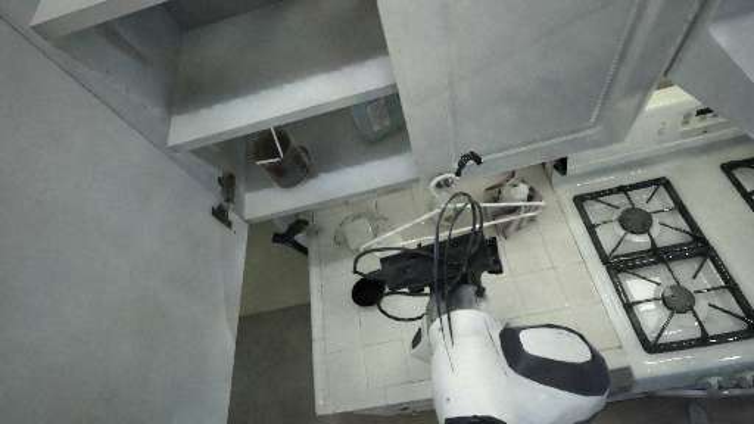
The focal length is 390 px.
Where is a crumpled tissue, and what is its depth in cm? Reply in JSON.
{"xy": [513, 195], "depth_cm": 99.0}
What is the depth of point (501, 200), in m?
1.043
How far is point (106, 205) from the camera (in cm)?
46.1
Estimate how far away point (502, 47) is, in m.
0.470
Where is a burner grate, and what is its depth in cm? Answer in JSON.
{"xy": [735, 287], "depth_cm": 93.0}
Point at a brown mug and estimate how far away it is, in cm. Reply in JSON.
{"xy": [290, 161], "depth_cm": 72.7}
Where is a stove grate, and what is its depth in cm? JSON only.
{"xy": [695, 243], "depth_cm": 100.7}
